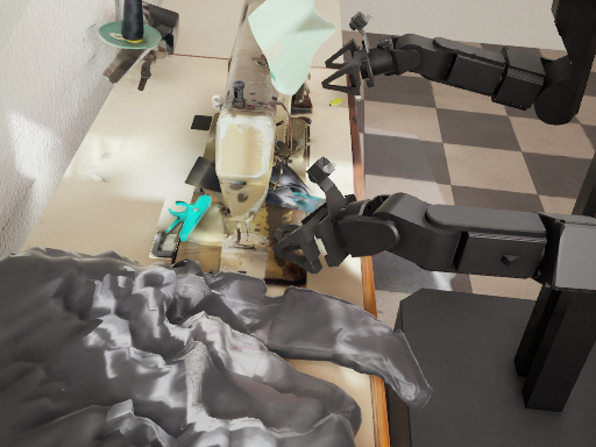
distance camera the spot at [82, 310]
(A) 1.15 m
(B) 0.73 m
(B)
Identify whichever of the teal thread snips at [190, 222] and the black thread cone at [129, 28] lies farther from the camera.
(A) the black thread cone
(B) the teal thread snips
(A)
please estimate depth for the green spool disc at [110, 36]
(A) 0.75 m
(B) 1.34 m
(C) 4.28 m
(D) 2.40 m
(B)
Need depth of the dark metal bracket at [120, 64] from the camera.
(A) 1.32 m
(B) 0.67 m
(C) 0.34 m
(D) 0.17 m
(A)
Could you estimate how far the spot at [169, 241] is from the camera?
(A) 2.12 m
(B) 4.51 m
(C) 1.00 m
(D) 9.59 m
(C)
